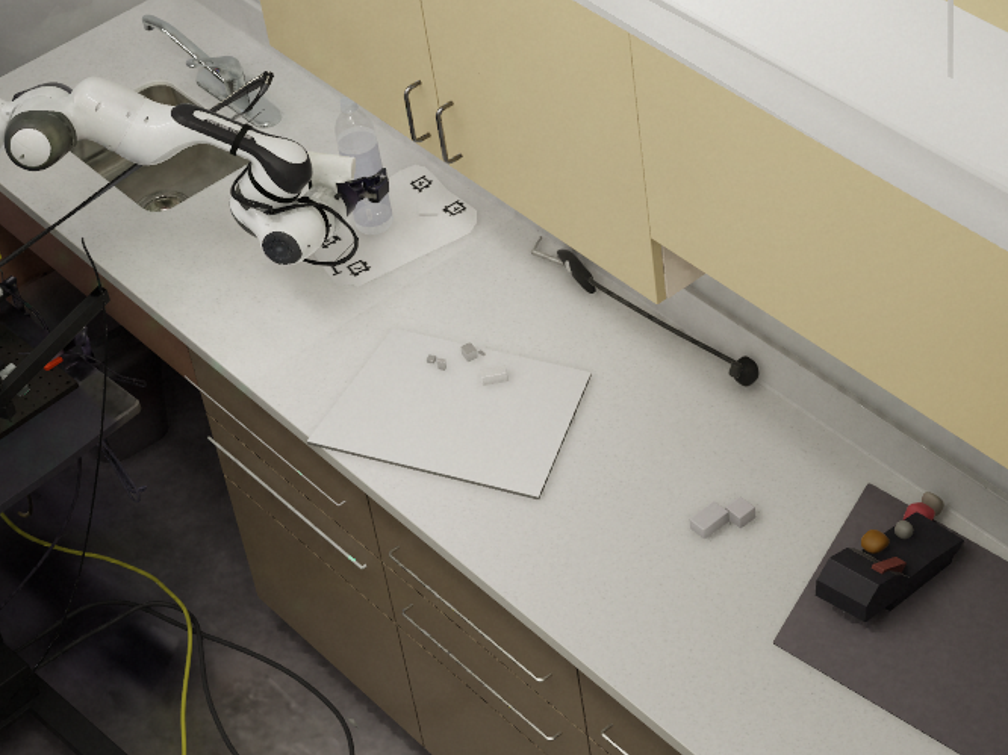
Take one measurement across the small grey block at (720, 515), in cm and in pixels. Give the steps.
True size ≈ 10.6 cm
Edge pixels: (690, 525), (753, 506)
Size in the image = √((753 − 690)² + (525 − 506)²) = 66 px
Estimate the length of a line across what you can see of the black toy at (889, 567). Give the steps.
True size ≈ 11.8 cm
Edge pixels: (864, 534), (910, 595)
Size in the image = √((910 − 864)² + (595 − 534)²) = 76 px
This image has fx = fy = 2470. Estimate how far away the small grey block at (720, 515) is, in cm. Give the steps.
Depth = focal length × true size / size in the image = 2470 × 10.6 / 66 = 396.7 cm
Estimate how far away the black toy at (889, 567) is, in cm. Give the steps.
Depth = focal length × true size / size in the image = 2470 × 11.8 / 76 = 383.5 cm
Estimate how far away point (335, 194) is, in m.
4.36
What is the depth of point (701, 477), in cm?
404.2
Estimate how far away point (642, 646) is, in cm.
378.8
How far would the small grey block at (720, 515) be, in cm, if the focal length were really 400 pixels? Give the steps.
Depth = focal length × true size / size in the image = 400 × 10.6 / 66 = 64.2 cm
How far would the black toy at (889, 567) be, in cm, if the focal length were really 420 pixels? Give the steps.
Depth = focal length × true size / size in the image = 420 × 11.8 / 76 = 65.2 cm
